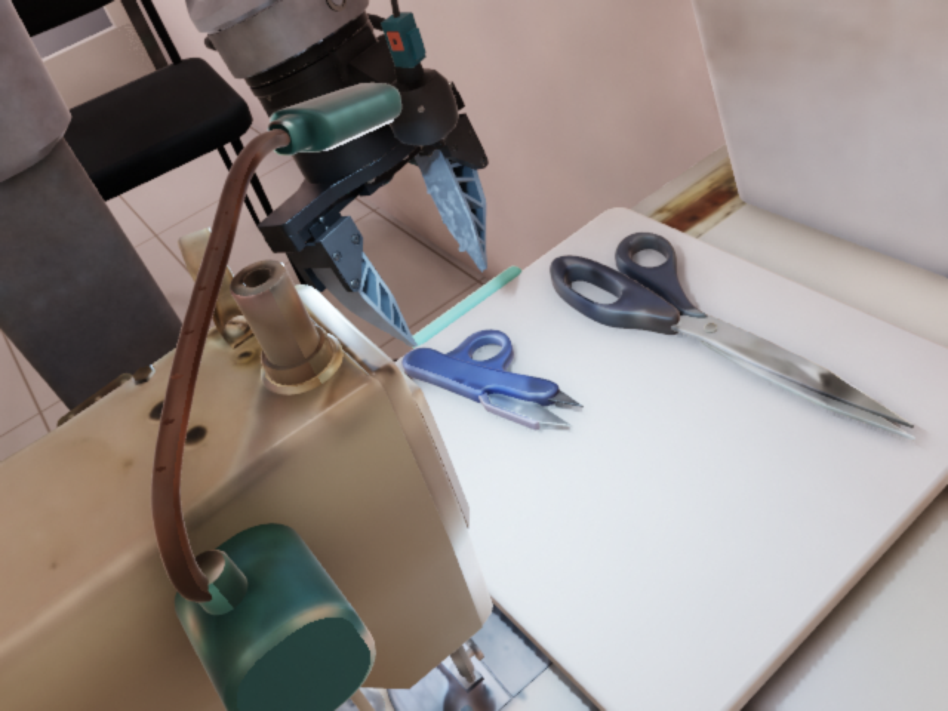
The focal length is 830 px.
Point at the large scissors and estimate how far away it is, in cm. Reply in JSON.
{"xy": [665, 308], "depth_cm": 50.4}
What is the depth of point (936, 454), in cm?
40.9
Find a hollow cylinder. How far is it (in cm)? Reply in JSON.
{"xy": [255, 298], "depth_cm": 21.5}
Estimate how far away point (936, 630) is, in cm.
36.3
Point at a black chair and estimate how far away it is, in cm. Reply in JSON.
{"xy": [150, 117], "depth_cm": 169.1}
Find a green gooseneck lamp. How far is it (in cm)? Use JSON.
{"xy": [299, 633], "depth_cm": 20.2}
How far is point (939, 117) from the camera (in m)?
0.439
